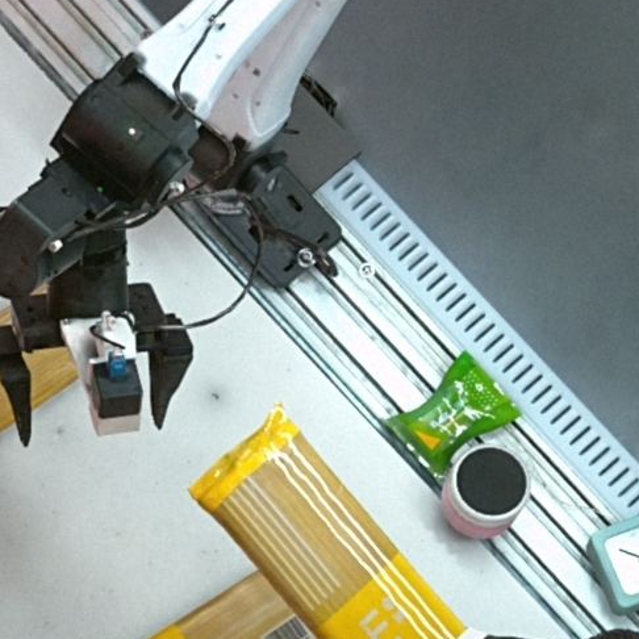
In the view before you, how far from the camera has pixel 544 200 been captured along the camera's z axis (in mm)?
2974

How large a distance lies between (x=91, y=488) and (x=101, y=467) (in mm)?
18

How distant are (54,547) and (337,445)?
23.1 cm

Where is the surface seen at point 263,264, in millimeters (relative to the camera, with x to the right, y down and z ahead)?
(-43, -42, 2921)

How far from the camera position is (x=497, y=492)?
2842 millimetres

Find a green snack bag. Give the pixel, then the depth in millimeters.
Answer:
[450,406], 2901 millimeters

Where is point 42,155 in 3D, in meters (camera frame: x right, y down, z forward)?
(-0.217, -0.128, 2.952)

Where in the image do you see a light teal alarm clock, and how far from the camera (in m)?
(637, 543), 2.872 m

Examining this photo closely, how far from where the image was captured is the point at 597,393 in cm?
293.3

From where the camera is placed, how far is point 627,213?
297.5cm

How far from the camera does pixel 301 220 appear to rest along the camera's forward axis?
9.624 feet

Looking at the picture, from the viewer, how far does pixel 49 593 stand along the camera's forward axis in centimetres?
285.7

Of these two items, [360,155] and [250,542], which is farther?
[360,155]

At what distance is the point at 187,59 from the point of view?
2.52 metres

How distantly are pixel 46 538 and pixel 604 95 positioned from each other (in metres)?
0.57

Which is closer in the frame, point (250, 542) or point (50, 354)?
point (250, 542)

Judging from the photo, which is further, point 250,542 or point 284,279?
point 284,279

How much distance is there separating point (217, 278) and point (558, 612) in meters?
0.37

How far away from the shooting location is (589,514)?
9.562 feet
